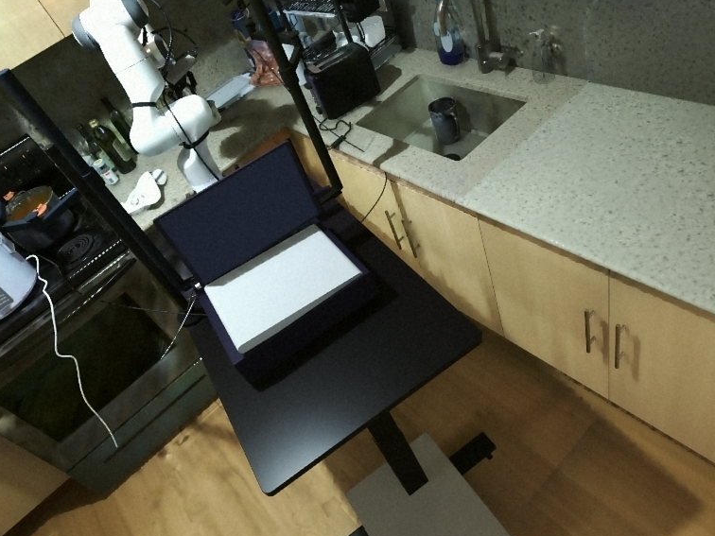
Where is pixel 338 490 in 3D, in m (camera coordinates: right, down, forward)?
(-0.072, 0.828, 2.020)

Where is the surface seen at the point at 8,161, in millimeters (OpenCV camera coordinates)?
(-1352, -413, 2105)

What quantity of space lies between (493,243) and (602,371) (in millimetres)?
531

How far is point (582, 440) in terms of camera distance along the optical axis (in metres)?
1.860

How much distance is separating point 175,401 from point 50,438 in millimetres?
480

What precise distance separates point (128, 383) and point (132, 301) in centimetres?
36.9

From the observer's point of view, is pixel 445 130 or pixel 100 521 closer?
pixel 445 130

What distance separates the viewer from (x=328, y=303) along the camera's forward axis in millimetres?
1343

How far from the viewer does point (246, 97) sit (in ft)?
8.210

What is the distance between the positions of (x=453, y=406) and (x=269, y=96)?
1.547 meters

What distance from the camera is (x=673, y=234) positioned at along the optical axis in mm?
1260

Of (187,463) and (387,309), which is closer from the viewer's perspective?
(387,309)

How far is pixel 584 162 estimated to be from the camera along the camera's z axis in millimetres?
1516

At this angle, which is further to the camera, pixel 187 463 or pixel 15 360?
pixel 187 463

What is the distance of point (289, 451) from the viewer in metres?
1.204

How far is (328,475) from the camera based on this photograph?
2070mm

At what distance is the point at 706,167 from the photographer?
1362 millimetres
